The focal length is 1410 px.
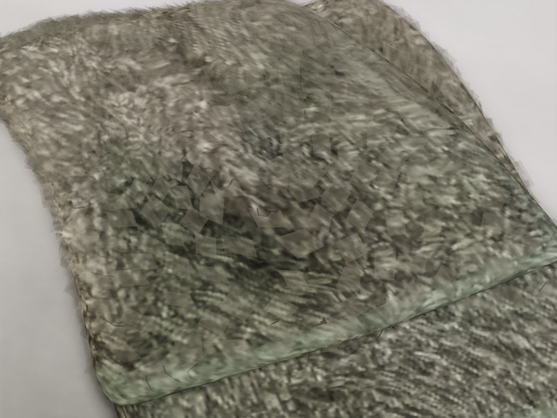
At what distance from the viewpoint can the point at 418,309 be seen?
36.6 cm

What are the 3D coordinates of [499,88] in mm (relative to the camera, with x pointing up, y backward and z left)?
(36, -424, -66)

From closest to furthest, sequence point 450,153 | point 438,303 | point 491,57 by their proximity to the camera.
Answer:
point 438,303, point 450,153, point 491,57

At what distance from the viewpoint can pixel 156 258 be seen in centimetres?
36.4

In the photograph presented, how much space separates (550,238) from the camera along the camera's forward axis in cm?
38.6

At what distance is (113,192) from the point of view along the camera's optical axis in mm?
374

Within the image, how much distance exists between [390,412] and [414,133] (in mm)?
89

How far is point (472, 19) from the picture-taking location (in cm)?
44.0

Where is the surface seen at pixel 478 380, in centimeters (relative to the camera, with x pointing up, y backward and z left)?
(-4.3, -35.8, -5.1)

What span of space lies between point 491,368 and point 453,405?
1.6 cm

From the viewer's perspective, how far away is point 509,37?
0.437m

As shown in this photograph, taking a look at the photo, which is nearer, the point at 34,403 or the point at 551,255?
the point at 34,403

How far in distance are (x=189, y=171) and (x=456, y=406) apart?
95 millimetres

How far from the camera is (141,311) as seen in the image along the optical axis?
13.95 inches

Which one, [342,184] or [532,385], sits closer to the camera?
[532,385]

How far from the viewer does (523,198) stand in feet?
1.287

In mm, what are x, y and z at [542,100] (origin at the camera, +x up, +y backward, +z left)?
(33, -424, -79)

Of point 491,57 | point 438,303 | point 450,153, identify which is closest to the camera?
point 438,303

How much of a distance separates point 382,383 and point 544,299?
5.3 cm

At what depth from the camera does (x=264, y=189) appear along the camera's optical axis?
0.380 meters

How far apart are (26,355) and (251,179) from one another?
7.7 centimetres

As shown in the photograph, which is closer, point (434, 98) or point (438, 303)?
point (438, 303)

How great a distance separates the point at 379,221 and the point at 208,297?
0.054 meters
